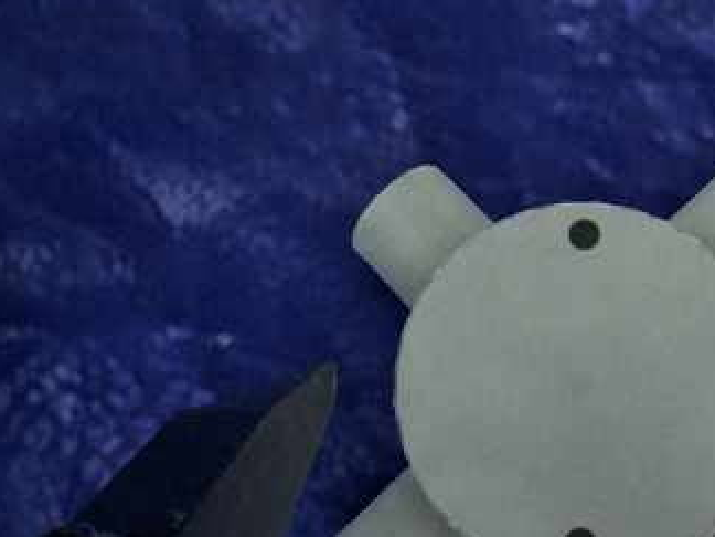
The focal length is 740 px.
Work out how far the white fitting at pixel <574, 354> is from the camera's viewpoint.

12.4 cm

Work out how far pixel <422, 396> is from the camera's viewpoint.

12.9 cm

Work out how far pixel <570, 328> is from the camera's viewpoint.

12.5 cm

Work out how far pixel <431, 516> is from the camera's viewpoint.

13.3 cm

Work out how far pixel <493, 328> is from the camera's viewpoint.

12.8 cm

